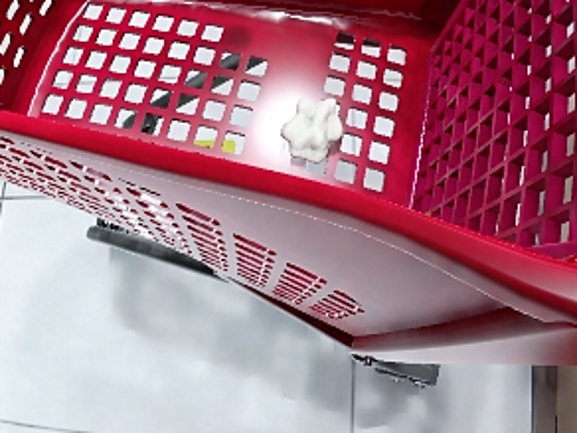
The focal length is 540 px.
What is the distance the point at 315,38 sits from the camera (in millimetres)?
503

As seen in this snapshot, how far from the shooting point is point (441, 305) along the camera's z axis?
21.2cm

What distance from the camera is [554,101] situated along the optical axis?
0.241 metres

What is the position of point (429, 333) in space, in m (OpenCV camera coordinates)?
(0.070, 0.057, 0.255)

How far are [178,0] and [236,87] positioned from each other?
11.5 centimetres

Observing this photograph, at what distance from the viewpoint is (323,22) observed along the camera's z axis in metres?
0.509

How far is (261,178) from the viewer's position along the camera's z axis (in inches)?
6.81

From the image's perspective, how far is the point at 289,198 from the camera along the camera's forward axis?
168mm

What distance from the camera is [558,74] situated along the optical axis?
0.246 metres

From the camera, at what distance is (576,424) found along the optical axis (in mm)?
609

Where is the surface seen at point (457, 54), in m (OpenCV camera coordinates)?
(0.140, -0.136, 0.420)

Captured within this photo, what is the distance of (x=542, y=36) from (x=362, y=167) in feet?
0.740

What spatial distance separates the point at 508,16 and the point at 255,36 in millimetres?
250

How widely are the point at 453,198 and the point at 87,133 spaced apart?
0.244m
